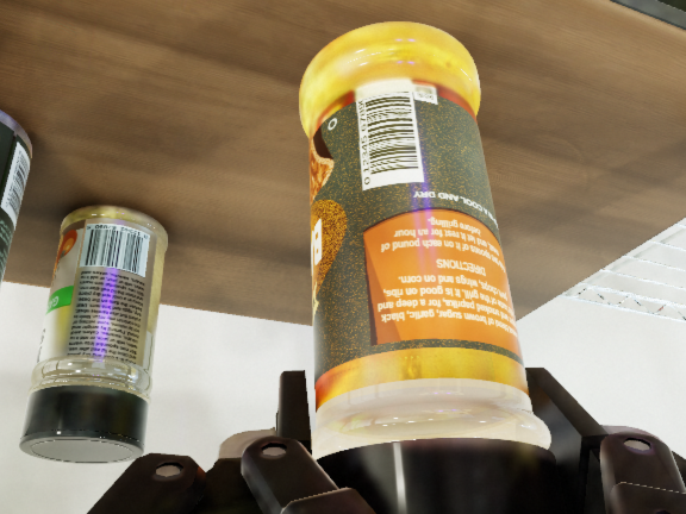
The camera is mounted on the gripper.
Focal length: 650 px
Q: Looking at this photo, is the seasoning shaker located at column 107, row 302 farther from the camera than the spot at column 334, row 194?
A: yes
Q: Looking at this photo, is the spot at column 561, row 482 farther from the camera than the spot at column 474, row 11?
A: no
Q: Looking at this photo, is the spot at column 494, row 293 farther from the camera than the spot at column 39, row 148?
A: no
Q: Looking at this photo, is the spot at column 368, row 239 farther from the camera than the spot at column 667, row 250?
A: no
Q: Can you estimate how far the spot at column 667, row 250 is from the seasoning shaker located at column 107, row 302? I need it in cm.
A: ~78.7 cm
